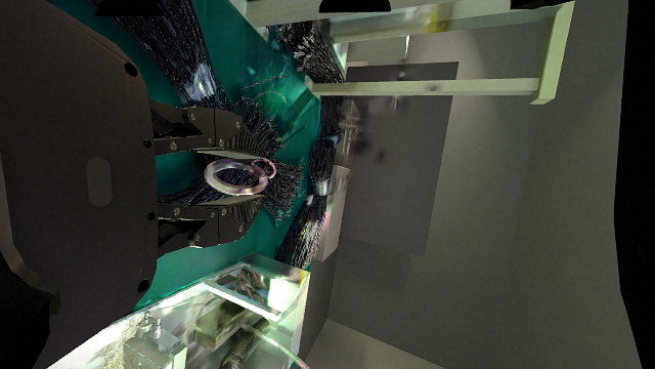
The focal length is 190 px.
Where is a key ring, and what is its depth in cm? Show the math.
Location: (217, 166)
Opposite edges: (240, 159), (241, 194)
Span in pixels = √((241 − 240)² + (194 − 159)²) = 35 px
Physical span ≈ 3.7 cm
Distance from the camera = focal length × physical span / span in pixels = 190 × 3.7 / 35 = 20.1 cm
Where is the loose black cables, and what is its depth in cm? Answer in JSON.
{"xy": [317, 51], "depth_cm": 58.9}
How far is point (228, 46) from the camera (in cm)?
37.7
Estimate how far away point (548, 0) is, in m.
0.015
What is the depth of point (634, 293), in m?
0.010
